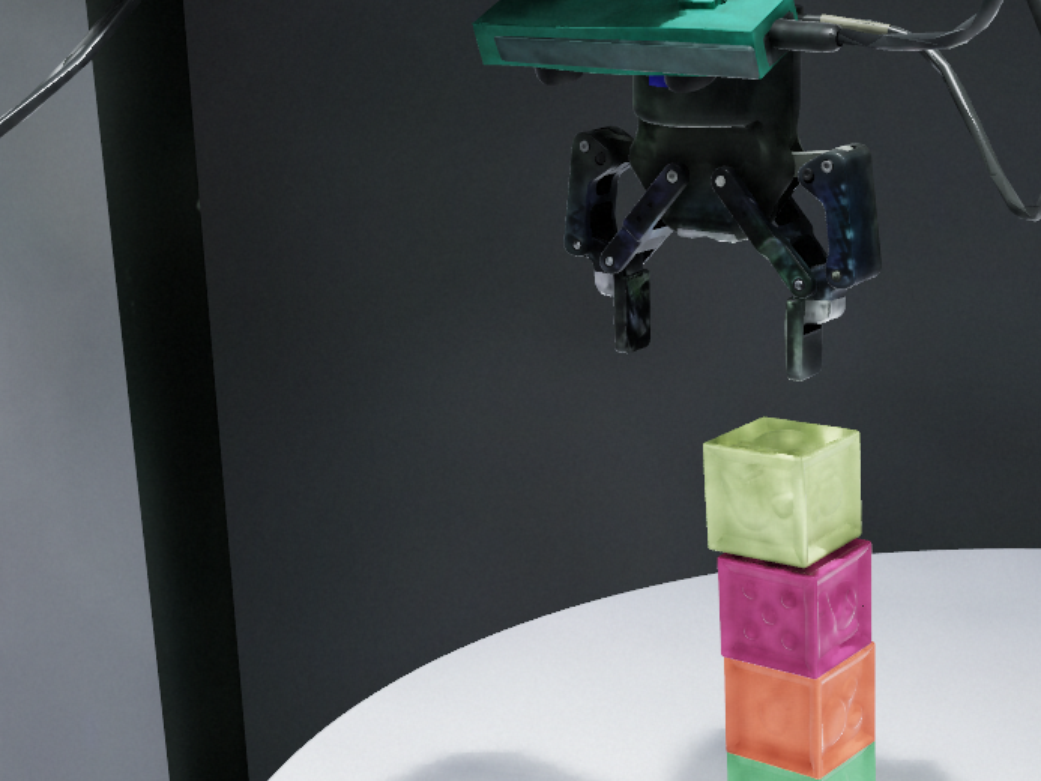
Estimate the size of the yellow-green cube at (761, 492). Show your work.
Actual size ≈ 7.5 cm
Opposite edges: (706, 492), (860, 492)
Size in pixels = 860 - 706 = 154 px
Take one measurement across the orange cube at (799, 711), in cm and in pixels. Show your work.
Actual size ≈ 7.4 cm
Opposite edges: (725, 714), (875, 709)
Size in pixels = √((875 - 725)² + (714 - 709)²) = 150 px
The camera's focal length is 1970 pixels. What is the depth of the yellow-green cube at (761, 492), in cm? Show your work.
Depth = focal length × actual size / size in pixels = 1970 × 7.5 / 154 = 95.9 cm
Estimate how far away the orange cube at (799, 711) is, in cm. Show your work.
Depth = focal length × actual size / size in pixels = 1970 × 7.4 / 150 = 97.2 cm
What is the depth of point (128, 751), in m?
2.156
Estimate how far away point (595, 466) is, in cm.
193.7
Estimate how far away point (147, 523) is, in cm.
214.9
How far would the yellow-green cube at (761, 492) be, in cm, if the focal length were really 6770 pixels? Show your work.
Depth = focal length × actual size / size in pixels = 6770 × 7.5 / 154 = 329.7 cm
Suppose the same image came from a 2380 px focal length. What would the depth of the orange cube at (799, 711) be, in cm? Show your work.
Depth = focal length × actual size / size in pixels = 2380 × 7.4 / 150 = 117.4 cm
